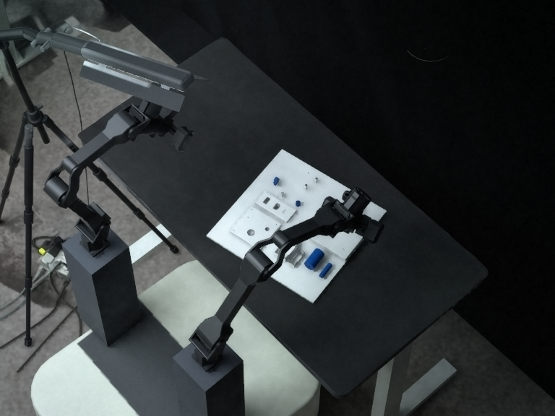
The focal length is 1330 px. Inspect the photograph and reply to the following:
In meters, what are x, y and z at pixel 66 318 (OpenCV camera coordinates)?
(-0.735, 0.383, 4.621)

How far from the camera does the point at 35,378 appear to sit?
417.8 centimetres

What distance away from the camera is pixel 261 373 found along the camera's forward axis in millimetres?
4192

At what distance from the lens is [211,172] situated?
13.232ft

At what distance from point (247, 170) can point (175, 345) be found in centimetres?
63.4

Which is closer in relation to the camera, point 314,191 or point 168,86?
point 168,86

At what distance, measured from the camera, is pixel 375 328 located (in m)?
3.753

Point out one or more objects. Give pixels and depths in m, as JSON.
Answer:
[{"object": "light stand", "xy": [133, 87], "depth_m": 3.335}, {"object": "large blue cylinder", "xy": [316, 257], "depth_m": 3.831}, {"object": "power strip", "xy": [53, 253], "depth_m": 4.715}]

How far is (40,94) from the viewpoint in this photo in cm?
515.4

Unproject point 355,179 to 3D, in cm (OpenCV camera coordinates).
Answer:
(23.5, -8.6, 402.4)

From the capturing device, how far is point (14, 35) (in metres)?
3.627

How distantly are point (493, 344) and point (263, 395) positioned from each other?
900 millimetres

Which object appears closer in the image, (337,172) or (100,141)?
(100,141)

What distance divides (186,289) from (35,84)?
50.78 inches

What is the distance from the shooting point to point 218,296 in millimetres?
4339

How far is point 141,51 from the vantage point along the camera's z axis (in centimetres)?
527.1

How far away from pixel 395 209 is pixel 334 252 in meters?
0.247
